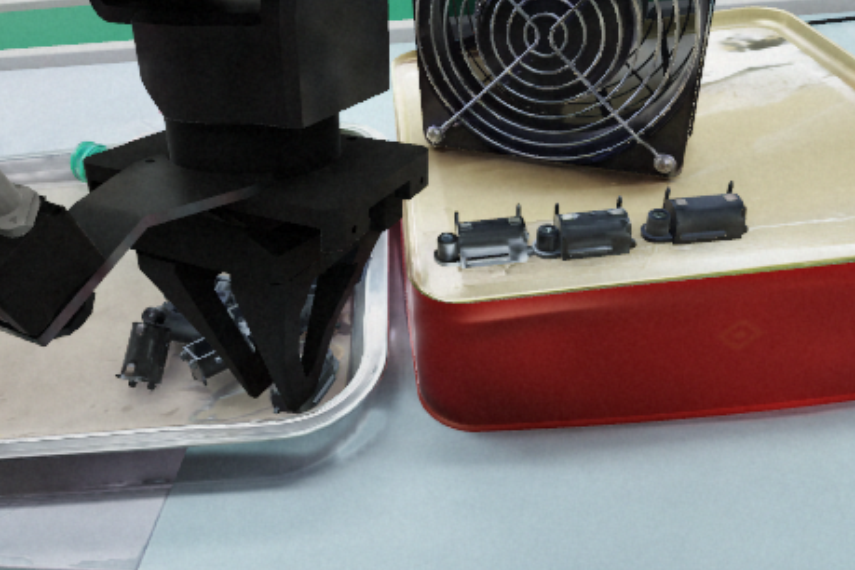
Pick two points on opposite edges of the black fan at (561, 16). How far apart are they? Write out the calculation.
Real size ≈ 12.2 cm
Edges: (413, 23), (713, 10)
Apparent size = √((713 − 413)² + (23 − 10)²) = 300 px
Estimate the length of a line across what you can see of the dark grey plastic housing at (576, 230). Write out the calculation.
Real size ≈ 3.4 cm
Edges: (536, 235), (631, 224)
Apparent size = √((631 − 536)² + (235 − 224)²) = 96 px
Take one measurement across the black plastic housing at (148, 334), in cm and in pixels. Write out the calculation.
Real size ≈ 3.5 cm
Edges: (137, 383), (155, 307)
Apparent size = √((155 − 137)² + (383 − 307)²) = 78 px
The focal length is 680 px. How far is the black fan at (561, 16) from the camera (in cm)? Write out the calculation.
Distance = focal length × real size ÷ apparent size = 680 × 12.2 ÷ 300 = 27.7 cm
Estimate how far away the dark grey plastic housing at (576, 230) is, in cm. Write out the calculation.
Distance = focal length × real size ÷ apparent size = 680 × 3.4 ÷ 96 = 24.1 cm
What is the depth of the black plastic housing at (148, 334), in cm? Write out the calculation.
Distance = focal length × real size ÷ apparent size = 680 × 3.5 ÷ 78 = 30.5 cm
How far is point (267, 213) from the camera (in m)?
0.196
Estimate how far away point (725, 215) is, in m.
0.250
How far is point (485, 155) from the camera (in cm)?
32.5
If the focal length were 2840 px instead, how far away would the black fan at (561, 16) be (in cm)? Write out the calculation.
Distance = focal length × real size ÷ apparent size = 2840 × 12.2 ÷ 300 = 115.5 cm
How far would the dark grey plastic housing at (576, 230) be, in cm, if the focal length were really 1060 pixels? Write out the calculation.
Distance = focal length × real size ÷ apparent size = 1060 × 3.4 ÷ 96 = 37.5 cm
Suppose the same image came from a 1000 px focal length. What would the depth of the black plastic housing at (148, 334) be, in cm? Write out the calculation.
Distance = focal length × real size ÷ apparent size = 1000 × 3.5 ÷ 78 = 44.9 cm
